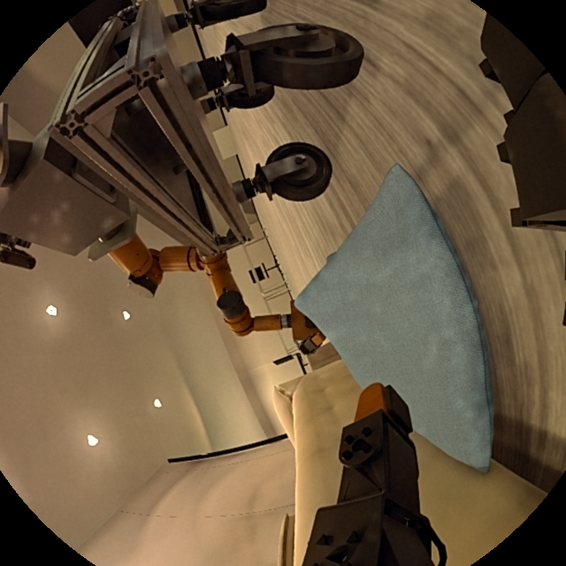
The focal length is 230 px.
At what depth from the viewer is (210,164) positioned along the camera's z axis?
0.282 meters

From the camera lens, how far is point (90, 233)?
1.660 ft

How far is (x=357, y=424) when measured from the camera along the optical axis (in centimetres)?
8.2

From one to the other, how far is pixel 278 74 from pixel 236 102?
518 millimetres

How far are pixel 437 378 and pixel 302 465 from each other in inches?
15.63

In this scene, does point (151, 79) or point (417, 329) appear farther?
point (417, 329)

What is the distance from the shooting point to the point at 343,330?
1.177ft

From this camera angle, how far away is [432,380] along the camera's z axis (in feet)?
0.776

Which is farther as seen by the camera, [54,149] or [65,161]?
[65,161]

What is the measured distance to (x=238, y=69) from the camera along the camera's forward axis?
0.214 metres

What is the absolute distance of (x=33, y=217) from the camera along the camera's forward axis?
309 mm

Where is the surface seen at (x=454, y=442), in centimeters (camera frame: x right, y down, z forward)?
(23.5, 21.9, 20.6)

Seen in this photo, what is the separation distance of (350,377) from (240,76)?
3.243 ft

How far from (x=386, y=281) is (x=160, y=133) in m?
0.621

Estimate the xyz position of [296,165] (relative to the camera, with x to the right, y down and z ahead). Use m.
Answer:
(0.033, -0.280, 0.510)

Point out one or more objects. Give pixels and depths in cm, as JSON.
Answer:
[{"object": "blue cushion", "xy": [394, 296], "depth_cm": 26.8}]

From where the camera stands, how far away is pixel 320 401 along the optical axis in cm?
75.6

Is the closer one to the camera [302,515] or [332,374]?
[302,515]
